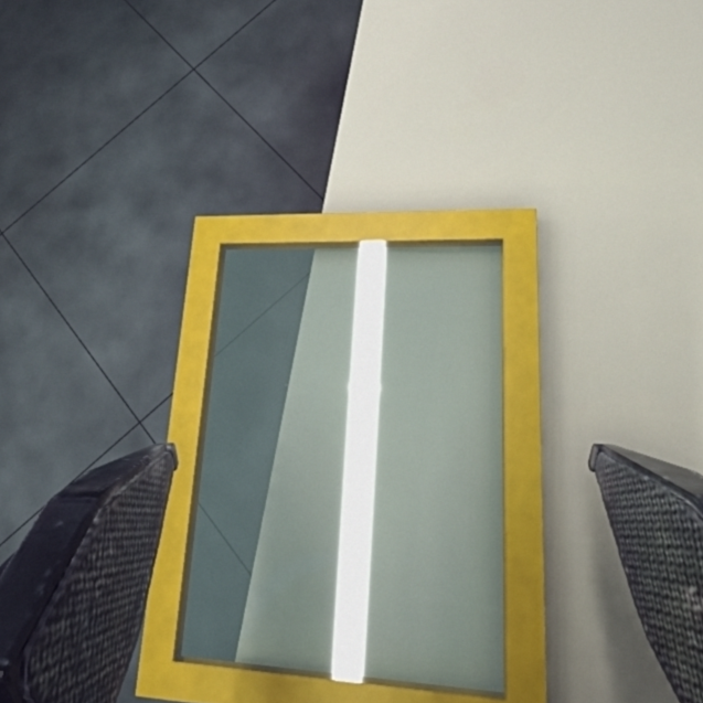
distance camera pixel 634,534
0.095 metres
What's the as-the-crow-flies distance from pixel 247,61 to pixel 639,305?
1.140 metres
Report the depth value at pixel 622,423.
0.147 metres
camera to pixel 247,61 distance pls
1.112 metres
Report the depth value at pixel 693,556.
0.078 metres
